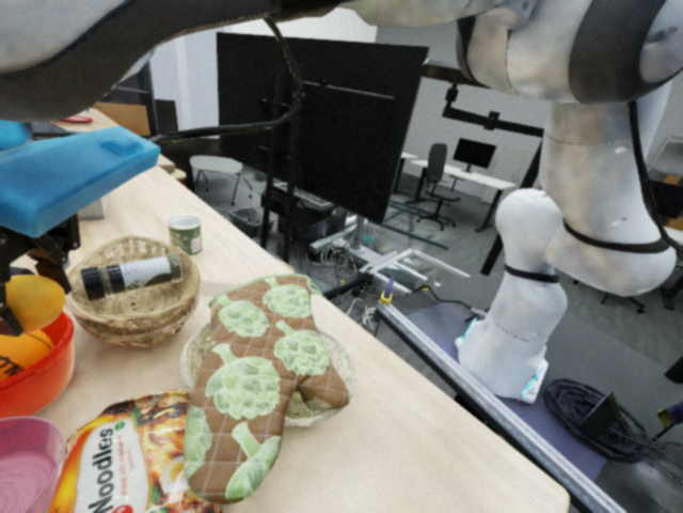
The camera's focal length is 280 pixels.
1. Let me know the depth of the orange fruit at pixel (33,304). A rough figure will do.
27 centimetres
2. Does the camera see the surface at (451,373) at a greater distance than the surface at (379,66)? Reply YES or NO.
NO
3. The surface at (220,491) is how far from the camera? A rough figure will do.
24 centimetres
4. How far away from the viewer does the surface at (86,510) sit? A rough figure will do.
24 centimetres
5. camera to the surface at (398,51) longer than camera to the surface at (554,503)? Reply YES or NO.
YES
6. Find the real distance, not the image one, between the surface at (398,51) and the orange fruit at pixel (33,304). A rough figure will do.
146 centimetres
